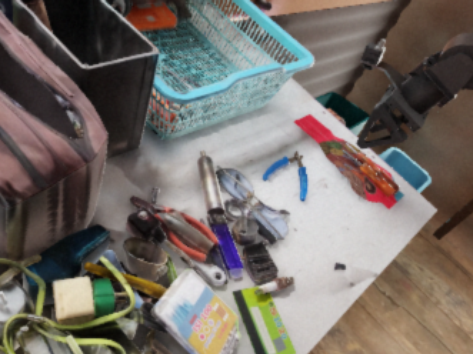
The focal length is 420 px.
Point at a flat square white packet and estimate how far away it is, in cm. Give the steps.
Position in the image: (209, 333)
Endpoints: (168, 288), (231, 352)
Size in pixels = √((231 - 168)² + (352 - 288)²) = 90 px
Actual size ≈ 9.8 cm
Distance from the camera = focal length × actual size / size in pixels = 420 × 9.8 / 90 = 45.7 cm
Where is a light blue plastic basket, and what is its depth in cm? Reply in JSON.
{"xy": [219, 87], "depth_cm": 56.6}
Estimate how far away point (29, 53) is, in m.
0.42
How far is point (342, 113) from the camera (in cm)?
166.5
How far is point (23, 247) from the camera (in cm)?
38.3
